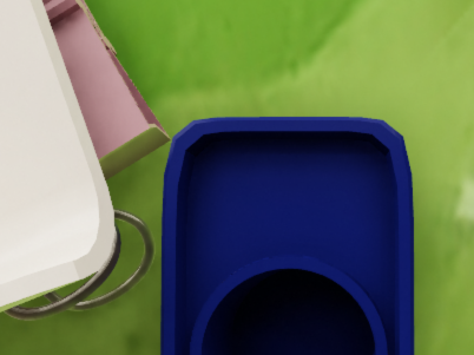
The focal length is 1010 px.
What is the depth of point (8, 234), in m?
0.100
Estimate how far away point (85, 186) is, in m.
0.096
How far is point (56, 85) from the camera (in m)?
0.097
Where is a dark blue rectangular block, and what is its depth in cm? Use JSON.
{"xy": [250, 296], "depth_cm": 12.1}
